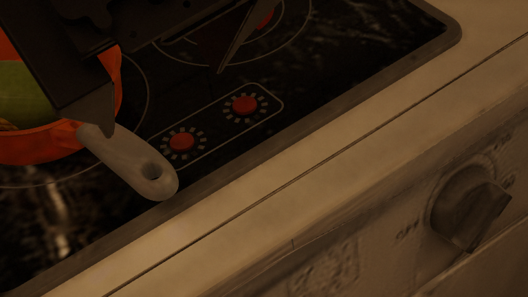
Question: Please report the distance between the lens and the stove knob. Give it in centimetres. A rough figure will do.
Answer: 53 centimeters

Question: Let me know the depth of the orange pan at pixel x=139, y=163. Give it in centimetres. A rough figure will do.
Answer: 45 centimeters

Question: To pick up the stove knob, how wide is it across? Give it in centimetres. A rough figure will do.
Answer: 3 centimeters

